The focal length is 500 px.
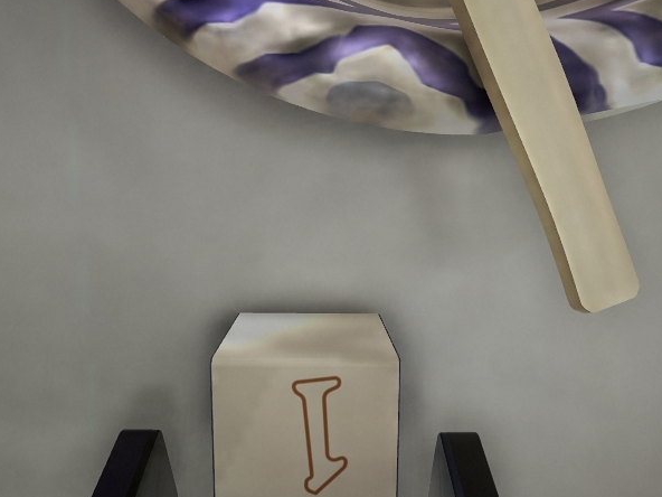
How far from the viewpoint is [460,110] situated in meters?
0.069

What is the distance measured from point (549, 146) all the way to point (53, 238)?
0.098 m

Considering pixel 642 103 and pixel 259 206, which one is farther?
pixel 259 206

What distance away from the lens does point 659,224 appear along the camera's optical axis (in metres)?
0.107

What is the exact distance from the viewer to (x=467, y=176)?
10.5 centimetres

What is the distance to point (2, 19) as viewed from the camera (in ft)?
0.332

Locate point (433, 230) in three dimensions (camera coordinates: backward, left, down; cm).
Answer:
(-10.7, -2.2, -0.4)

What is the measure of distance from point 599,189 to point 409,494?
0.274ft

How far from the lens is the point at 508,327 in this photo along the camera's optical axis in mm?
110

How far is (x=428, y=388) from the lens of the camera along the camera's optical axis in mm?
111

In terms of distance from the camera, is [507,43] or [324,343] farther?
[324,343]

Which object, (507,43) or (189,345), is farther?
(189,345)

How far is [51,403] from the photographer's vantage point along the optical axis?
0.111 meters

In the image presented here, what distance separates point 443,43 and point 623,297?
4.1 centimetres

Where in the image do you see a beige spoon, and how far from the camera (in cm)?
[535,83], 6.4 cm

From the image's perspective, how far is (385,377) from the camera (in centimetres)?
7.9

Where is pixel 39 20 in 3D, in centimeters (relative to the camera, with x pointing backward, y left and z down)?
(-10.1, 5.9, -4.6)

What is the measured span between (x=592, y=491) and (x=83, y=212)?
0.130 m
